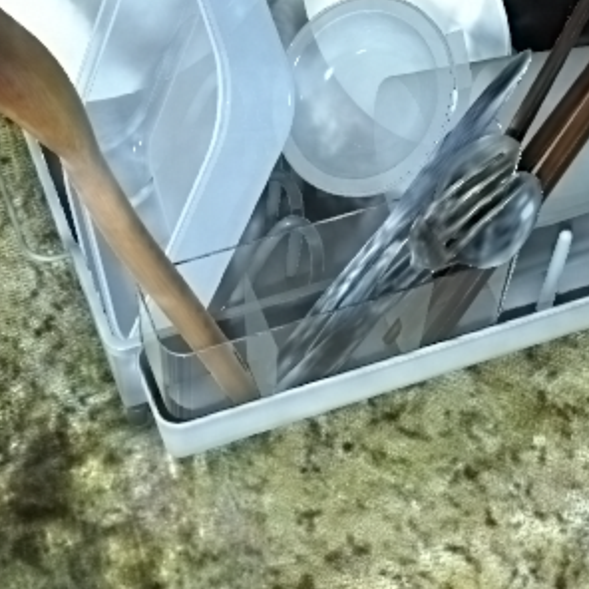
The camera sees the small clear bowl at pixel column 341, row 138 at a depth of 32.5 in.
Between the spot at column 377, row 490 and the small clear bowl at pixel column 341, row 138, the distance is 8.1 in.
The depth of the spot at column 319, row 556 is 35.5 in.
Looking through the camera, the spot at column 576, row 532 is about 36.0 in away.
